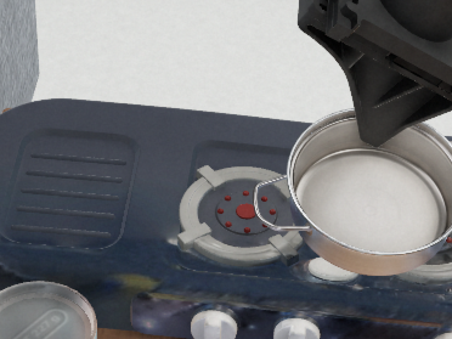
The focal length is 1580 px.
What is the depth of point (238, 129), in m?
1.01
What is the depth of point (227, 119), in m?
1.01
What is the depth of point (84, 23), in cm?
224.1
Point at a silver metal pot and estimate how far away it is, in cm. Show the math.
Pixel: (423, 205)
Endpoints: (306, 128), (443, 243)
Apparent size = √((443 − 306)² + (243 − 128)²) = 179 px
Actual size ≈ 10.2 cm
Distance = focal length × actual size / apparent size = 1580 × 10.2 / 179 = 90.0 cm
